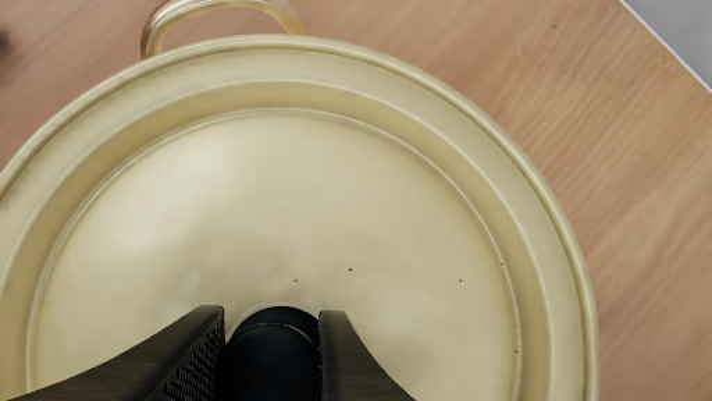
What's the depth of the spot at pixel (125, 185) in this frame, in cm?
14.0 centimetres.
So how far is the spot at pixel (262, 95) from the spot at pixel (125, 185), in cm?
4.4 centimetres.
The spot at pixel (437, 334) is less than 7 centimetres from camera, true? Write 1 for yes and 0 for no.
0
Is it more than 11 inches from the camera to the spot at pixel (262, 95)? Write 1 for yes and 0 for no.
0
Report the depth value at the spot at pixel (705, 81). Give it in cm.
25.4 centimetres.
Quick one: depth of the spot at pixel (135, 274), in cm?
13.2 centimetres.
